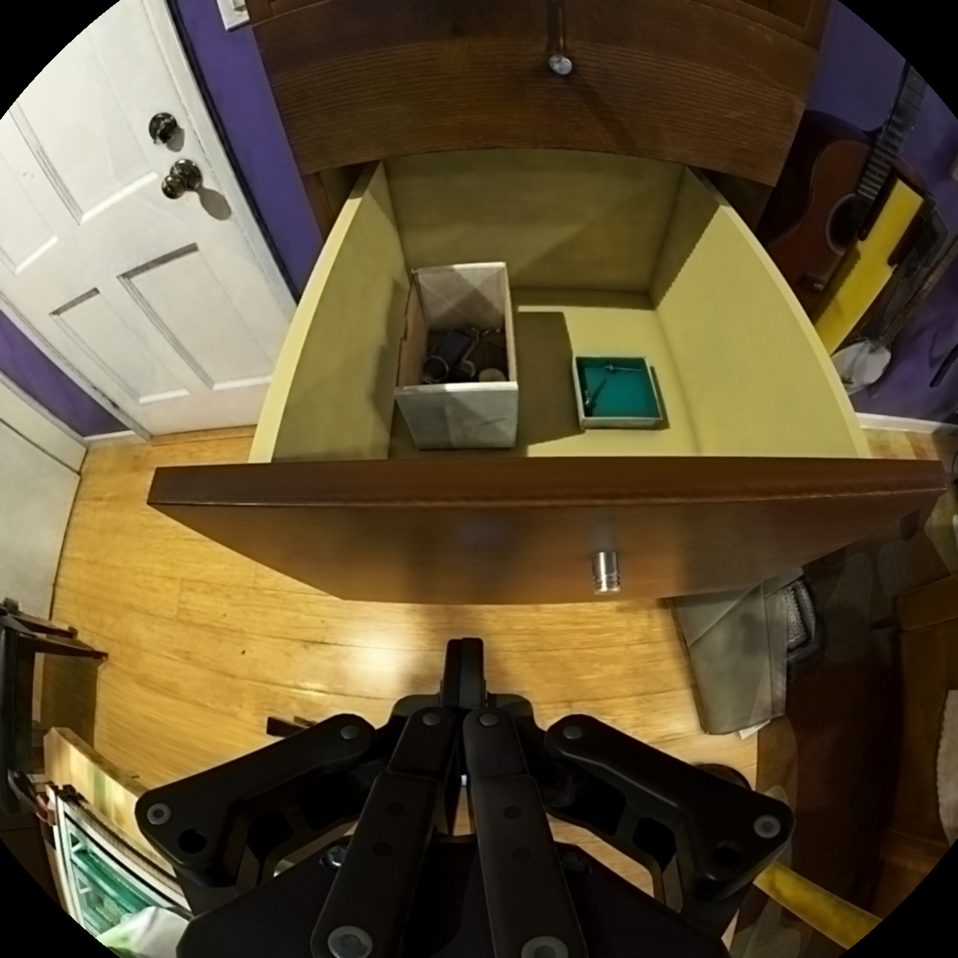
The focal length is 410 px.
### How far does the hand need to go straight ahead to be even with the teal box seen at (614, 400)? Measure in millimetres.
245 mm.

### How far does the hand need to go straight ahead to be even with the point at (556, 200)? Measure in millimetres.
242 mm.

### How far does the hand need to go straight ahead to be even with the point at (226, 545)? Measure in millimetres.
42 mm.

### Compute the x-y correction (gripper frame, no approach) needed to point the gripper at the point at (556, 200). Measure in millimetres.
Right by 77 mm; up by 289 mm.

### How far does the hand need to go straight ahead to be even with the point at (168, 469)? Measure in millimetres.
6 mm.

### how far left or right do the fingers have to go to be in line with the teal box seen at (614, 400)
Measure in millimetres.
Right by 127 mm.

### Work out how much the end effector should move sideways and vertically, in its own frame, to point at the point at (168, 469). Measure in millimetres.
Left by 112 mm; up by 65 mm.

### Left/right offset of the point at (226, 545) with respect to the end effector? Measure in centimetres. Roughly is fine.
Left by 11 cm.

